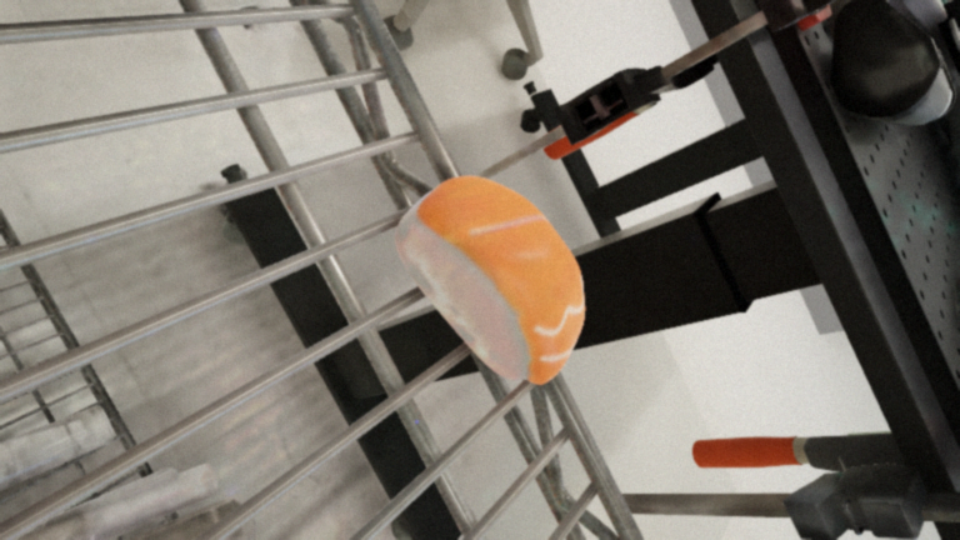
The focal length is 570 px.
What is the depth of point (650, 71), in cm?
28.7
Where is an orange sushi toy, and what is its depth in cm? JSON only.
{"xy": [494, 284], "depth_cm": 13.7}
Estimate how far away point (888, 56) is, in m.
0.284
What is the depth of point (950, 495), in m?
0.294
